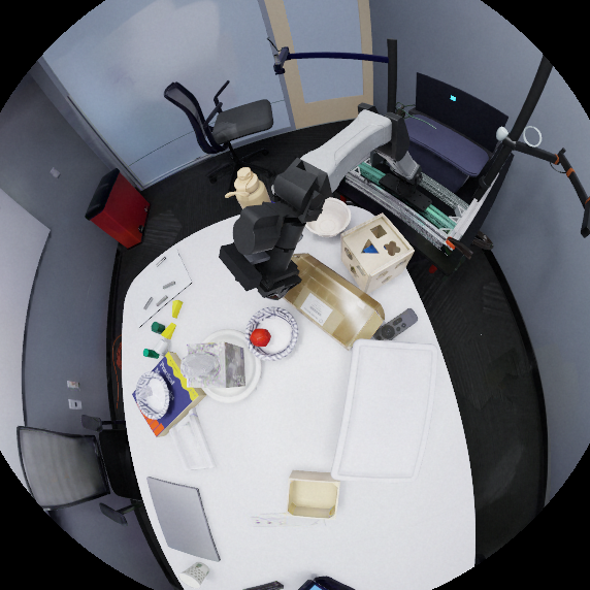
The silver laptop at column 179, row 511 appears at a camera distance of 48.0 cm.
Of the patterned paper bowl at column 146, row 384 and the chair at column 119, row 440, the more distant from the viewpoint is the chair.
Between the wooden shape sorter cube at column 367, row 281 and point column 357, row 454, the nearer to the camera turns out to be point column 357, row 454.
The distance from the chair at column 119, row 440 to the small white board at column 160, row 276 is 104.9 cm.
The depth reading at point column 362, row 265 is 54.7 cm.
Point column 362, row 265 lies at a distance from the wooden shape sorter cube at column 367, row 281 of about 4.5 cm.
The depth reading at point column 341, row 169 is 33.2 cm.
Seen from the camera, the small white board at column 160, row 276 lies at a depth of 80.4 cm.
